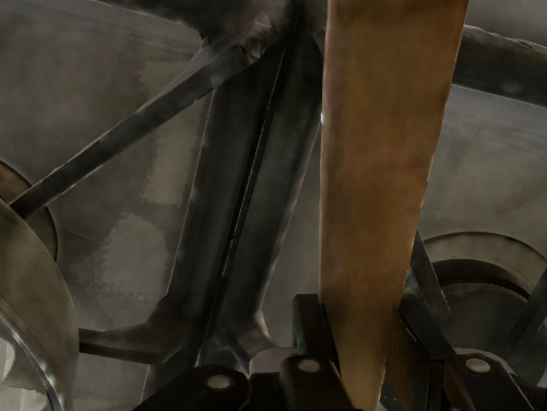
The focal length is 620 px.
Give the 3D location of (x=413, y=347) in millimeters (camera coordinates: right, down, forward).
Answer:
(31, 32, 141)

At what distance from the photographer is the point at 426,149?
0.138 m

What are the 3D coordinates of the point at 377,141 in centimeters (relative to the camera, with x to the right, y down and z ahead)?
(2.2, -1.4, 13.7)

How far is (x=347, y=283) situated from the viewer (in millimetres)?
156

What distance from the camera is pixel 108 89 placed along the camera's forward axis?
0.238 m

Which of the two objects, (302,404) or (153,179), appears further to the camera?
(153,179)

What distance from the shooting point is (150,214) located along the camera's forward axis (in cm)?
26.4

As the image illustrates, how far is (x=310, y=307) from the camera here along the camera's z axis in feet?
0.517

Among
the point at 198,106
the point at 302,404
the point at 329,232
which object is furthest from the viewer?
the point at 198,106

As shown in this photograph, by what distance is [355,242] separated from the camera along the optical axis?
0.150 m

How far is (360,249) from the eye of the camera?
15.1 centimetres

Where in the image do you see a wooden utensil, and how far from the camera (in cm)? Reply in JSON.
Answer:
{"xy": [396, 102], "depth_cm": 13.3}

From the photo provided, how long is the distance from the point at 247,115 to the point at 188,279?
2.70 inches

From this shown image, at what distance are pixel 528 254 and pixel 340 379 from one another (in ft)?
0.642

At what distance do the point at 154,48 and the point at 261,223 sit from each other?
0.076m

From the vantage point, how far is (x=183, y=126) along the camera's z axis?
0.811 ft

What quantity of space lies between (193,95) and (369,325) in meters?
0.082
